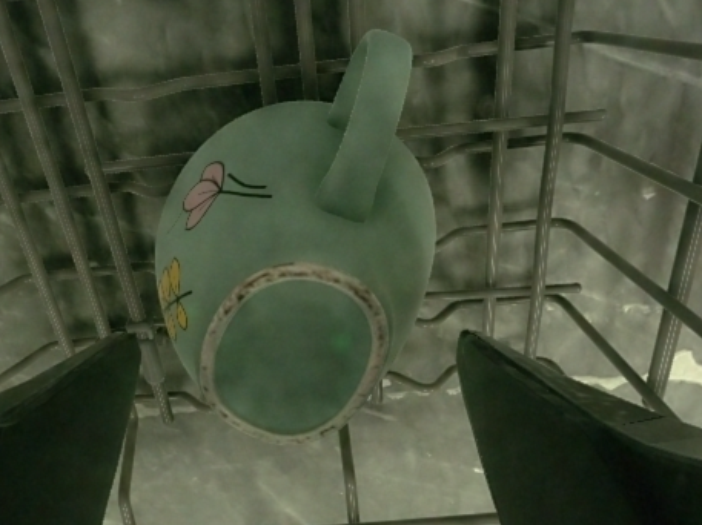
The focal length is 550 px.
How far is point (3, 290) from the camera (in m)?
0.19
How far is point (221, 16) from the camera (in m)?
0.16
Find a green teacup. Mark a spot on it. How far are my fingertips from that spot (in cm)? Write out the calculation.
Where the fingertips would meet: pixel (295, 328), depth ≈ 14.5 cm
Green teacup: pixel (309, 206), depth ≈ 12.2 cm
Forward = object depth - fingertip depth = 12.2 - 14.5 = -2.3 cm
Right of the fingertips ≈ 0.3 cm
Down from the fingertips ≈ -2.9 cm
Distance = √(forward² + right² + down²) = √((-2.3)² + 0.3² + (-2.9)²) = 3.7 cm
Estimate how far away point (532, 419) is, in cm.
10.4
